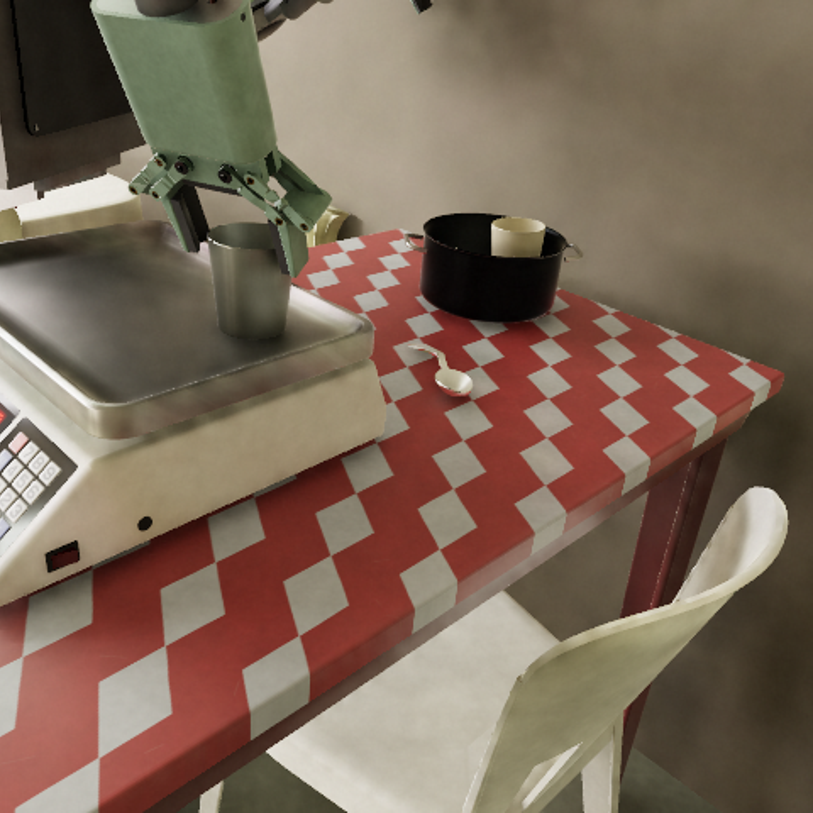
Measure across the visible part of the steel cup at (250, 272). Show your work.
Physical span ≈ 9.6 cm
Edge pixels: (244, 222), (258, 338)
Span in pixels = √((258 - 244)² + (338 - 222)²) = 117 px
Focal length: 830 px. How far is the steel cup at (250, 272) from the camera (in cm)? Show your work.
Distance = focal length × physical span / span in pixels = 830 × 9.6 / 117 = 68.1 cm
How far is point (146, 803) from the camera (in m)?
0.429
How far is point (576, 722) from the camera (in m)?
0.657
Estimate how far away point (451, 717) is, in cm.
89.9
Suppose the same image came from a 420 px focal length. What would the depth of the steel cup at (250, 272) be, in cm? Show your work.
Distance = focal length × physical span / span in pixels = 420 × 9.6 / 117 = 34.5 cm
